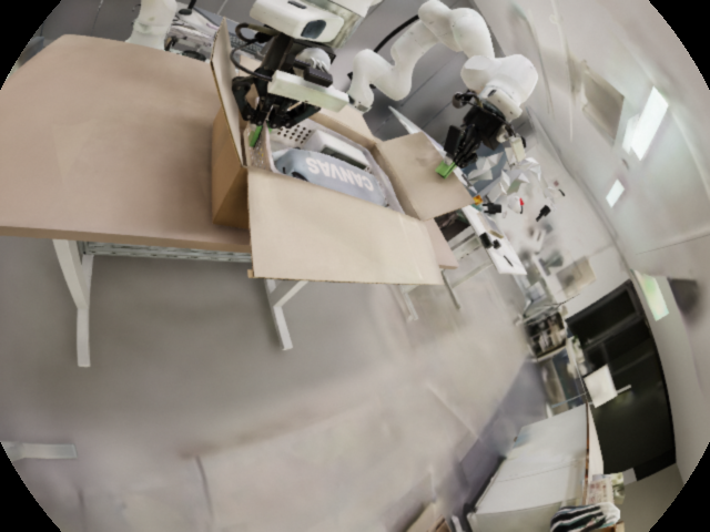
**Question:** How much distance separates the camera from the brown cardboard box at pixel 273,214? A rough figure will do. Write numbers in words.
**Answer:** Twenty-six centimetres.

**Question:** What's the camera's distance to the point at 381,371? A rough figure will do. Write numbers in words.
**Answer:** One hundred sixty centimetres.

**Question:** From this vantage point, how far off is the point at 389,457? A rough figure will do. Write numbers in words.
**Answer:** One hundred twenty-seven centimetres.

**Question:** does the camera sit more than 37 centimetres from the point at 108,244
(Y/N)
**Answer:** Y.

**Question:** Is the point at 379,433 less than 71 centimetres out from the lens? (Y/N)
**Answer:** N.

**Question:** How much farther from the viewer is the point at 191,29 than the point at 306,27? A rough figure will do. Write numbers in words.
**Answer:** Fifty-five centimetres.

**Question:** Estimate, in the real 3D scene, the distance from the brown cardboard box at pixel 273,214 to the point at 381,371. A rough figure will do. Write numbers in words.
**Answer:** One hundred fifty-four centimetres.

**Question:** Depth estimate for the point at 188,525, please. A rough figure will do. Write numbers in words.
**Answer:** Fifty-two centimetres.

